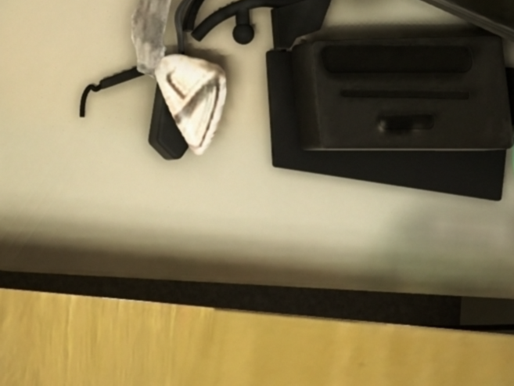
To pick up the black case, how wide is it across? Measure in m. Answer in JSON.
Answer: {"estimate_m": 0.1}
Give me a length estimate for the black case. Measure in m. Answer in JSON.
Answer: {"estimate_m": 0.2}
